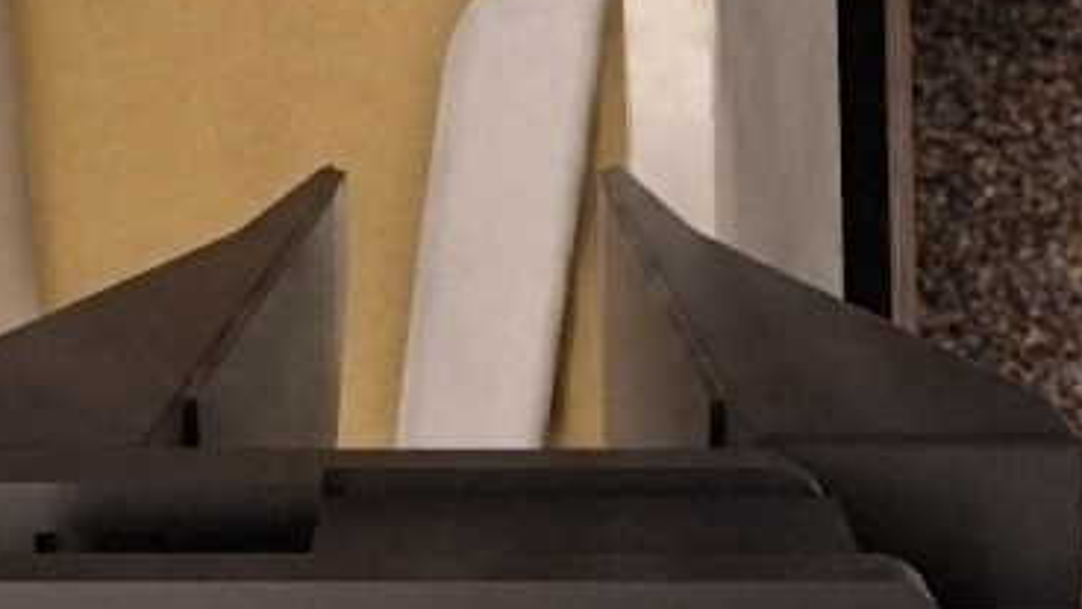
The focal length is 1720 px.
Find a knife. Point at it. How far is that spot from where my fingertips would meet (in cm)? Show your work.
Where the fingertips would meet: at (472, 225), depth ~ 18.0 cm
Knife: at (454, 363), depth ~ 32.3 cm
Forward = object depth - fingertip depth = 32.3 - 18.0 = 14.3 cm
Right of the fingertips ~ -0.6 cm
Down from the fingertips ~ 3.8 cm
Distance = sqrt(forward**2 + right**2 + down**2) = sqrt(14.3**2 + (-0.6)**2 + 3.8**2) = 14.8 cm
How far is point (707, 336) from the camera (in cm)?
12.1
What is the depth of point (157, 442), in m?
0.10
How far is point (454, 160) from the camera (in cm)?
32.1
